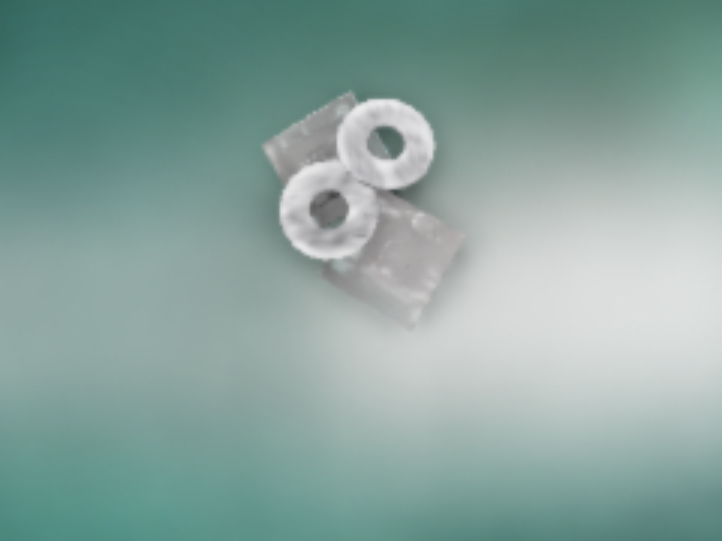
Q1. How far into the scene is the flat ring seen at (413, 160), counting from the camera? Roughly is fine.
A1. 0.25 metres.

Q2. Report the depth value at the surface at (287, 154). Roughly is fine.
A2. 0.25 metres.

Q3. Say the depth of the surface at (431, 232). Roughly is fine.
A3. 0.24 metres.

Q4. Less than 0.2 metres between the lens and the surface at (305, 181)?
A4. Nope.

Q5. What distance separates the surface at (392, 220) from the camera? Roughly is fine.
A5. 0.25 metres.

